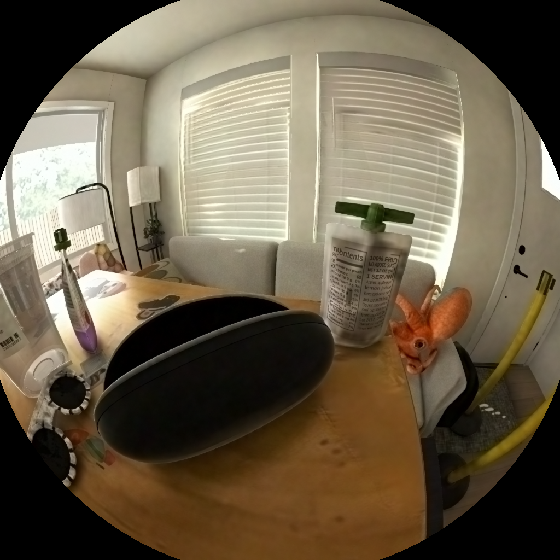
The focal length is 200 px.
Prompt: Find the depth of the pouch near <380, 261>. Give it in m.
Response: Estimated at 0.150 metres.

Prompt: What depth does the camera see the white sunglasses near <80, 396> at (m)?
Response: 0.091 metres from the camera.

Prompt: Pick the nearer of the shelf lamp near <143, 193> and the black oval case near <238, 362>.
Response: The black oval case is nearer.

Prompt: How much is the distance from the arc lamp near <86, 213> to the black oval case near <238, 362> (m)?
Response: ~1.547 metres

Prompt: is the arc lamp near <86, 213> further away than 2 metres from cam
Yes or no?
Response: no

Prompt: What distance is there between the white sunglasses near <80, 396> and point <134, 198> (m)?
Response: Looks like 1.809 metres.

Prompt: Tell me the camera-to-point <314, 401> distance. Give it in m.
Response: Somewhere near 0.131 metres.

